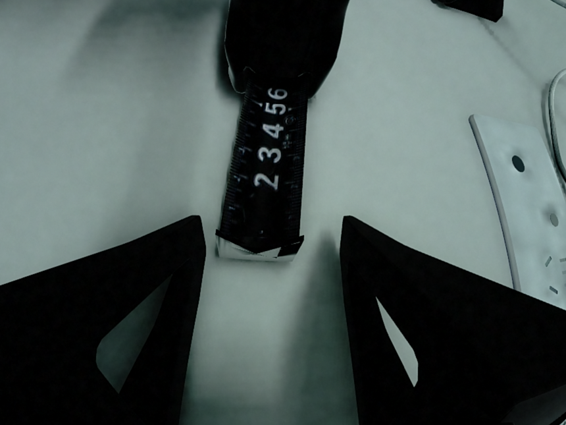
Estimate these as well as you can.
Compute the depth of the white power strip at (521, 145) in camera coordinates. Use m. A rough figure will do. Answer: about 0.14 metres
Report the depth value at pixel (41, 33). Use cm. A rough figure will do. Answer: about 13 centimetres
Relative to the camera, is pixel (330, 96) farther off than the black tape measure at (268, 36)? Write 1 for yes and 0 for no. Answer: 1
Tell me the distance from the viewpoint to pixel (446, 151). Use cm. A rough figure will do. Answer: about 13 centimetres
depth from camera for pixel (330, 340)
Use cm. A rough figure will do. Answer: about 10 centimetres
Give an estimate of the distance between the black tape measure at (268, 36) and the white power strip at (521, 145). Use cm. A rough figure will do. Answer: about 14 centimetres
